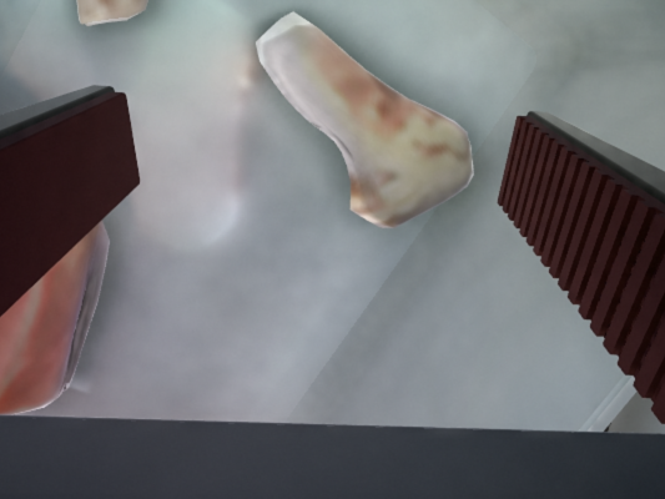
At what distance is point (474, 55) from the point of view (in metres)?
0.18

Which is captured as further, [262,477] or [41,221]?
[41,221]

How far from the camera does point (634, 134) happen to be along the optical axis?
14.5 centimetres

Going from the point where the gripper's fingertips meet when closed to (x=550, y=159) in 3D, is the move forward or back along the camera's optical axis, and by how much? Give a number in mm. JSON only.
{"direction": "back", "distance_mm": 35}

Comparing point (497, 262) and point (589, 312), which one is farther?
point (497, 262)

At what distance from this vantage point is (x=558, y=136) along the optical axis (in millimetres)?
89

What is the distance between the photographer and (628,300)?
0.06 meters

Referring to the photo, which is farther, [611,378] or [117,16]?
[117,16]

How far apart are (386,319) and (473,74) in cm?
10.9

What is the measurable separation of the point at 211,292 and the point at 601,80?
0.17 metres

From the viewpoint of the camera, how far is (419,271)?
0.20 meters

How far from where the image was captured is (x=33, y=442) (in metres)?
0.02

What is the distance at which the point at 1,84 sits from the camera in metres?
0.16

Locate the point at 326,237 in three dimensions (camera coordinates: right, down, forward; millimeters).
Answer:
(-2, -5, 197)

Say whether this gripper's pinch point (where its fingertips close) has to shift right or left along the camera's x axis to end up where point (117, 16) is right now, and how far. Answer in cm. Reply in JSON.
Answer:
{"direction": "left", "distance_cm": 6.5}

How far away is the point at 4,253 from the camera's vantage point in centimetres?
6.8

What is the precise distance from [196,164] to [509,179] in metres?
0.12

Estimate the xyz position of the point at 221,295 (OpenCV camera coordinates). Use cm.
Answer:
(-4.6, 1.9, 19.8)

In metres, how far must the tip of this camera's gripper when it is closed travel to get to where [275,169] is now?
0.07

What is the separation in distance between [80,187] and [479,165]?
15.5 cm

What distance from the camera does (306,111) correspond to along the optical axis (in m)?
0.16

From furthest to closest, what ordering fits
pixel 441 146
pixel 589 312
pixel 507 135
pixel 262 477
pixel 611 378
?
pixel 507 135, pixel 441 146, pixel 611 378, pixel 589 312, pixel 262 477

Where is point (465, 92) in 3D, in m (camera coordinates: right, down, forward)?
(0.053, -0.063, 0.186)

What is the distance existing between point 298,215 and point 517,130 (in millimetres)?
105

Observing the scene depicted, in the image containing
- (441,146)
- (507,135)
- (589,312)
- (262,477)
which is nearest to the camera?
(262,477)

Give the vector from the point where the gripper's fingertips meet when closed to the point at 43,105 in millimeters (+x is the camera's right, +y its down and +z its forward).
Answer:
(-50, 4, -36)
